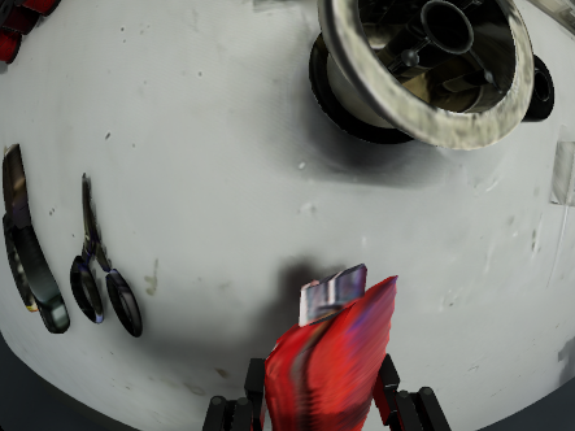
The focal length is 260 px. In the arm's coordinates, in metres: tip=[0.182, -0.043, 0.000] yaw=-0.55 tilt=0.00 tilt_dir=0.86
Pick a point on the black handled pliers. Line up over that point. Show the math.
Black handled pliers: at (27, 268)
Spot straight below the gripper: (314, 315)
Error right in the picture: about -0.232 m
Error up in the picture: about 0.015 m
Picture right, in the arm's axes = (cos(yaw), sin(yaw)) = (cos(-0.55), sin(-0.55)) = (0.853, -0.523)
Picture up, in the arm's axes = (-sin(yaw), cos(yaw)) = (0.523, 0.853)
Move = error right * picture right + error up * picture up = -0.232 * (0.853, -0.523) + 0.015 * (0.523, 0.853) = (-0.190, 0.134) m
Goal = tip + move = (0.182, -0.043) + (-0.190, 0.134) = (-0.008, 0.091) m
Distance to move = sqrt((-0.190)^2 + 0.134^2) = 0.232 m
Lined up already (within 0.02 m)? 0.232 >= 0.02, so no
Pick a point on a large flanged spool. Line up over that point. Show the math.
Large flanged spool: at (388, 18)
Spot straight below the gripper: (314, 315)
Error right in the picture: about 0.034 m
Error up in the picture: about 0.163 m
Picture right, in the arm's axes = (cos(yaw), sin(yaw)) = (cos(-0.55), sin(-0.55)) = (0.853, -0.523)
Picture up, in the arm's axes = (-sin(yaw), cos(yaw)) = (0.523, 0.853)
Move = error right * picture right + error up * picture up = 0.034 * (0.853, -0.523) + 0.163 * (0.523, 0.853) = (0.114, 0.121) m
Goal = tip + move = (0.182, -0.043) + (0.114, 0.121) = (0.296, 0.078) m
Distance to move = sqrt(0.114^2 + 0.121^2) = 0.166 m
Lined up already (within 0.02 m)? 0.166 >= 0.02, so no
